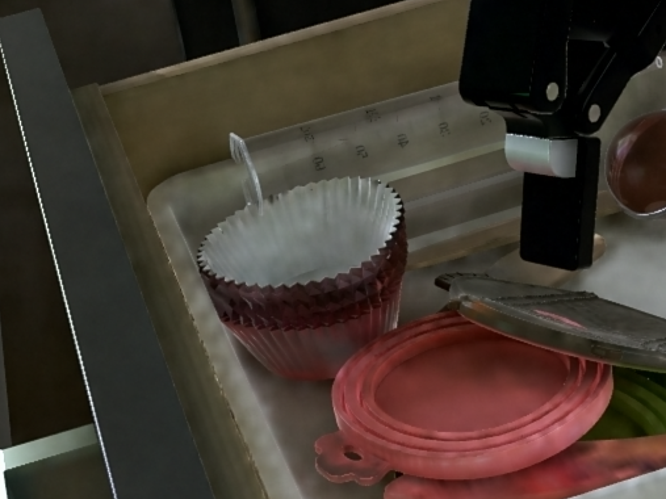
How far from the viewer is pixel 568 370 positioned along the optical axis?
0.45m

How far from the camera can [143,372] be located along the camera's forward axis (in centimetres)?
30.5

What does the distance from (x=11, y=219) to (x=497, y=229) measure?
0.42m

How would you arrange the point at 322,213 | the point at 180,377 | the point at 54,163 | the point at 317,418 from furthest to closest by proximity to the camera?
the point at 322,213 > the point at 317,418 > the point at 54,163 > the point at 180,377

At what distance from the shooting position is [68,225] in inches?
14.64

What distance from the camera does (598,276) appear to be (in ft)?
1.70

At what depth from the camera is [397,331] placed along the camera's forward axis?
1.569ft

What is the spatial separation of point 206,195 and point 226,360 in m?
0.13

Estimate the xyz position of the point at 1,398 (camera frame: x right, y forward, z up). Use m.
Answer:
(-0.114, 0.464, -0.051)

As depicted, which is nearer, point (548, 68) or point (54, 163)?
point (548, 68)

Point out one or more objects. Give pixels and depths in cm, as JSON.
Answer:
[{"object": "wooden spatula", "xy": [505, 227], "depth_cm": 54.9}, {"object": "tea ball", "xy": [650, 146], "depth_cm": 52.1}, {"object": "fluted cup", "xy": [352, 242], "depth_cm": 51.1}, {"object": "grey disc", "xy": [611, 325], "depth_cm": 47.2}]

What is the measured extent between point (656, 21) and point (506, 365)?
13.2cm

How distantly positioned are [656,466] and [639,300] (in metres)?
0.11

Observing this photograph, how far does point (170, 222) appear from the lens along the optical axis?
50.8 cm

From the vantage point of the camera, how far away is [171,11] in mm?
834

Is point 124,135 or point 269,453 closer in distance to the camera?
point 269,453

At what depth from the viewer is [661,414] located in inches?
16.94

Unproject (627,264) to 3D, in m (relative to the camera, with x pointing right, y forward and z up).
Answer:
(0.111, 0.521, -0.006)
